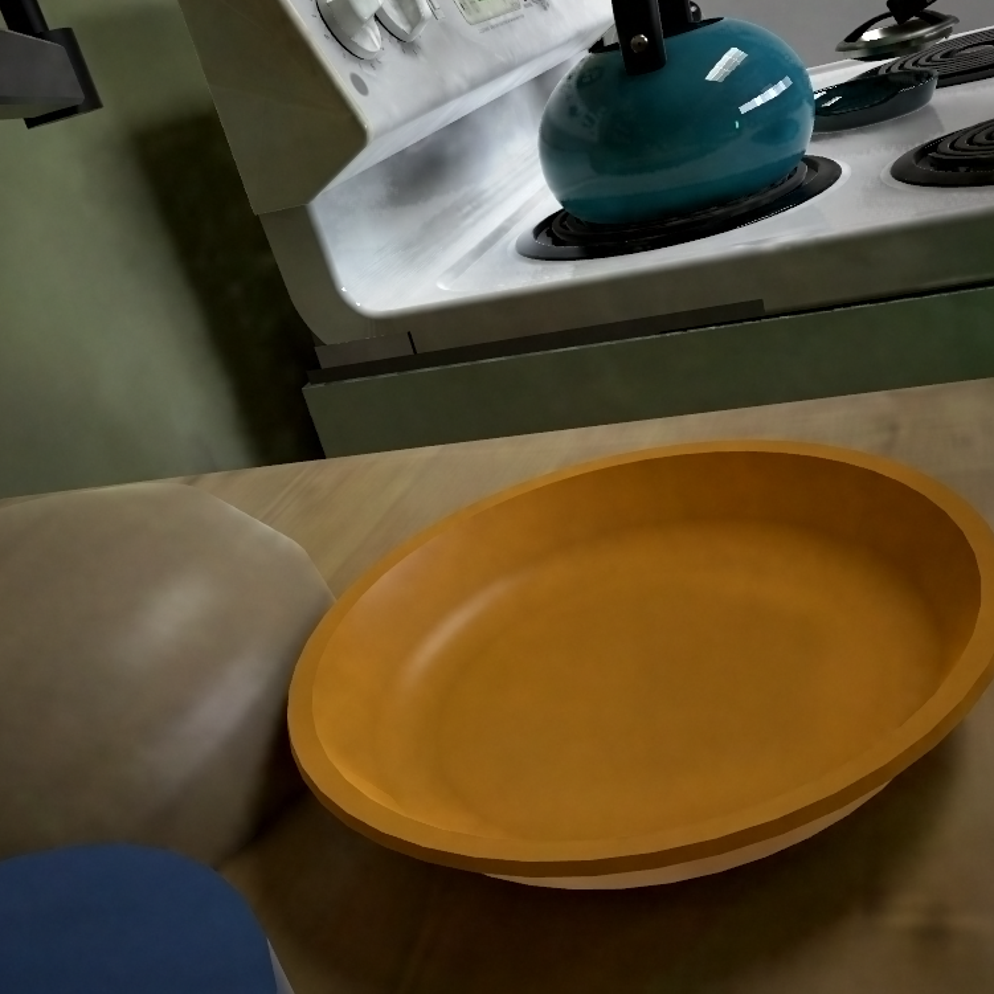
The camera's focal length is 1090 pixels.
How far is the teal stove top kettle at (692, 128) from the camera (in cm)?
75.3
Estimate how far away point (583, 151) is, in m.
0.736
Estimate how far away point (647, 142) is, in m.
0.711
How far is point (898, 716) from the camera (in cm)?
24.8
